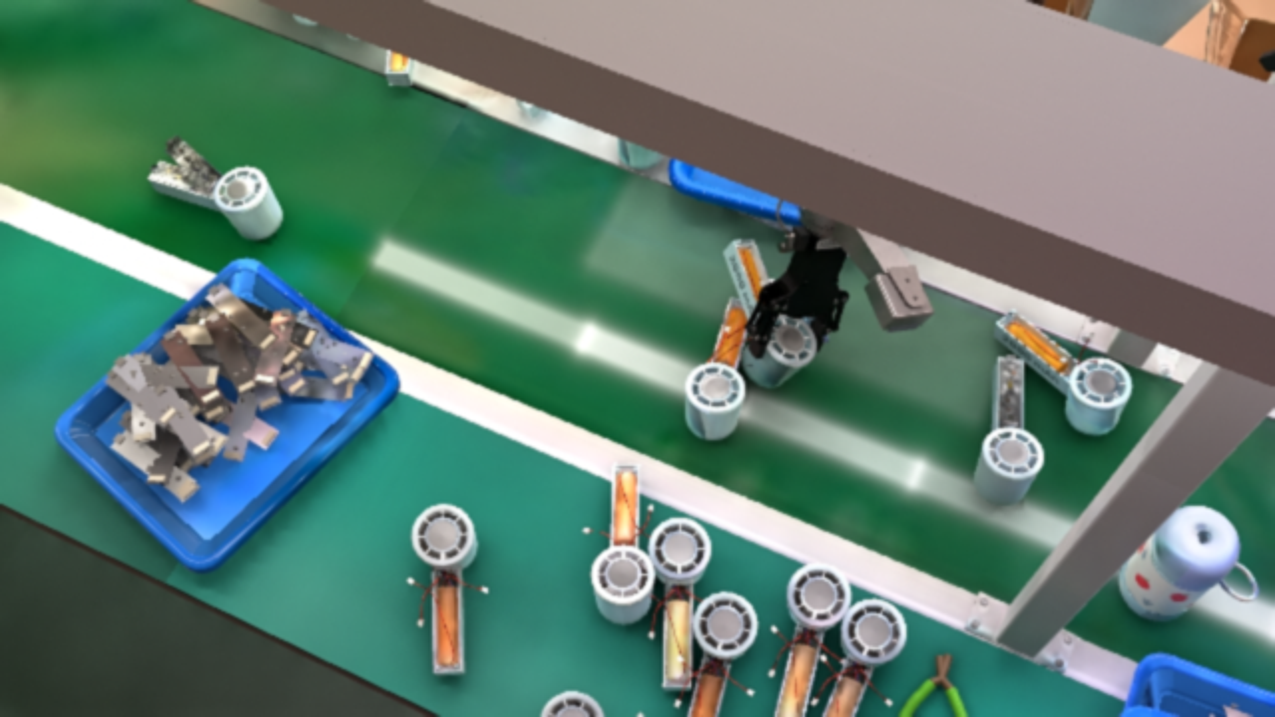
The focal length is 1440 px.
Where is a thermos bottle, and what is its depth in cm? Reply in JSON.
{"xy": [1148, 586], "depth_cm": 130.9}
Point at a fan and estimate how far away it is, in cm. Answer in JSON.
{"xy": [1013, 451], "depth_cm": 137.2}
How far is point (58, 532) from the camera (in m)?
1.409
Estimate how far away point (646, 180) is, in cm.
158.8
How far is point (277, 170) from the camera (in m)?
1.601
